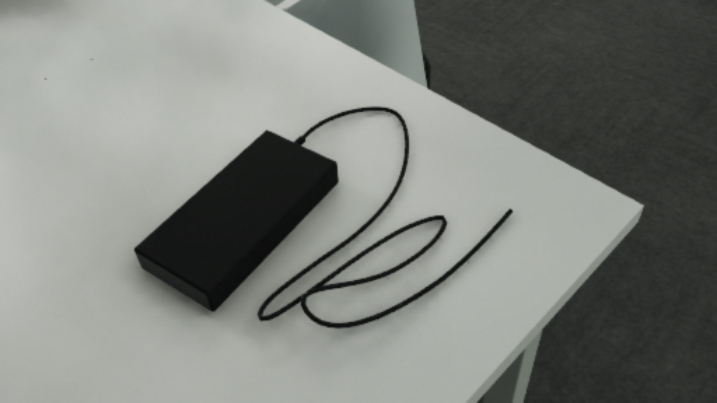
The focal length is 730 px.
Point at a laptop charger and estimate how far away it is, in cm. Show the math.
Location: (259, 188)
Opposite edges: (168, 285), (305, 148)
Size in the image = √((305 − 168)² + (285 − 148)²) = 194 px
Physical size ≈ 18.7 cm
Depth = focal length × physical size ÷ size in the image = 730 × 18.7 ÷ 194 = 70.4 cm
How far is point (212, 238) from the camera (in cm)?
64.5
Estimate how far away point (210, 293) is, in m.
0.608
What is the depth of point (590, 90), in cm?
196.5
